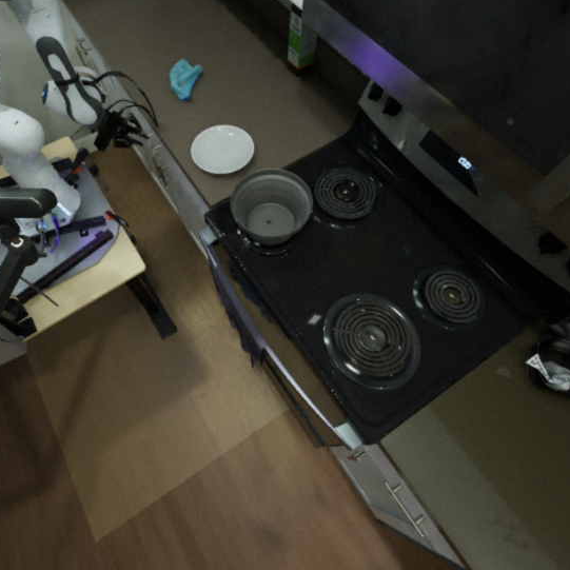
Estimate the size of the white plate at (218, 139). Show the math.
Actual span ~ 20.3 cm
Opposite edges: (190, 149), (253, 149)
Span in the image = 253 - 190 = 63 px
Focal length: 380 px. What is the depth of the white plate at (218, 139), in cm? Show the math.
Depth = focal length * actual span / span in the image = 380 * 20.3 / 63 = 122.4 cm
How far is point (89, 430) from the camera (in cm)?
174.0
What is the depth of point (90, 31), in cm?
154.5
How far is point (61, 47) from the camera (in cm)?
94.6
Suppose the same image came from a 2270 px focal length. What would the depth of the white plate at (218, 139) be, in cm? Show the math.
Depth = focal length * actual span / span in the image = 2270 * 20.3 / 63 = 731.4 cm
